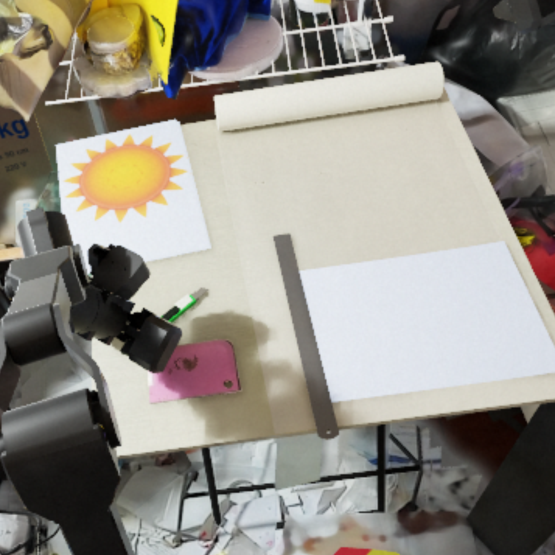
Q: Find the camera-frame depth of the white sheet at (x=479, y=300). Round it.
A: approximately 89cm
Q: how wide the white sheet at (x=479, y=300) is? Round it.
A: approximately 29cm
